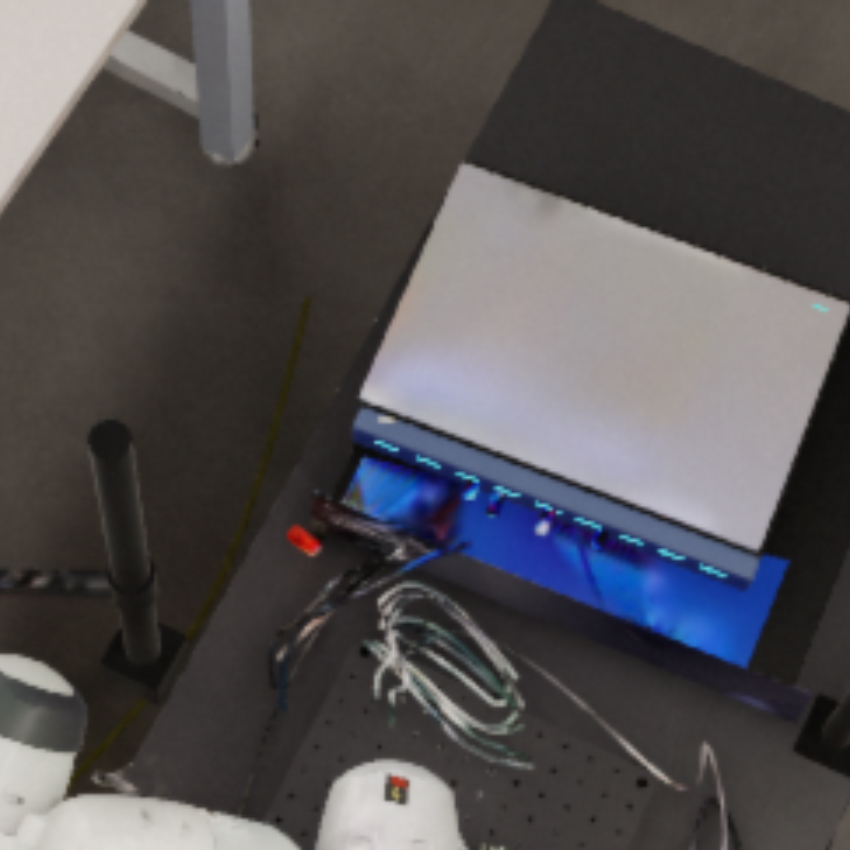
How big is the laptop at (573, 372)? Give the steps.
Actual span ≈ 38.6 cm
Endpoints: (398, 308), (798, 454)
Span in the image = √((798 − 398)² + (454 − 308)²) = 426 px
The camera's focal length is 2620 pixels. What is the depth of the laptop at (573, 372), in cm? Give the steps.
Distance from the camera = focal length × actual span ÷ span in the image = 2620 × 38.6 ÷ 426 = 237.4 cm
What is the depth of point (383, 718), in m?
2.394
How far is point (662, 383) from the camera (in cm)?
238.0
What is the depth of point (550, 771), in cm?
237.7
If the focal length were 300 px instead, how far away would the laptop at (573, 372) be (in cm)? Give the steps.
Distance from the camera = focal length × actual span ÷ span in the image = 300 × 38.6 ÷ 426 = 27.2 cm
